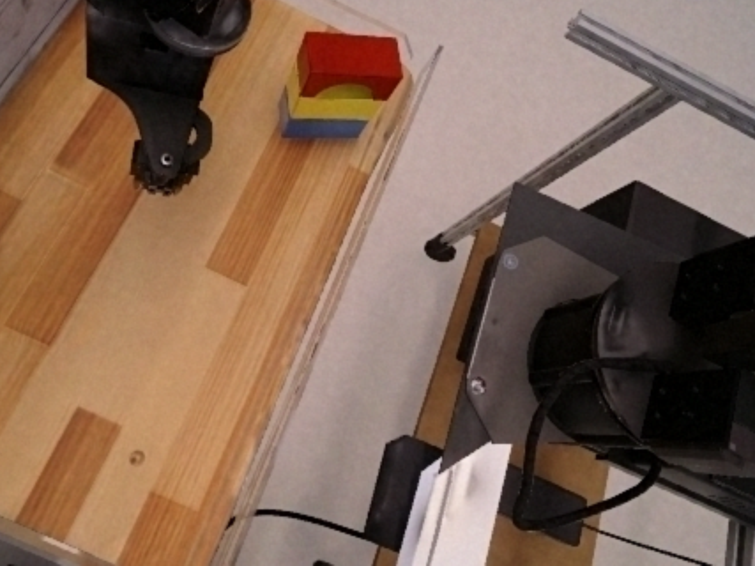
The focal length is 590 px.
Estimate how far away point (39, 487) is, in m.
0.328
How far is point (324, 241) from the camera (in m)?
0.415
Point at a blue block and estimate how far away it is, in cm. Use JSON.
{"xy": [345, 131], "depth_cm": 43.3}
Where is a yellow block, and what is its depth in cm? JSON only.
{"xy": [347, 96], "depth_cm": 38.8}
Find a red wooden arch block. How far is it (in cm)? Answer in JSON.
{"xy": [343, 61], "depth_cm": 35.9}
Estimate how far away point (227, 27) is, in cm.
21.5
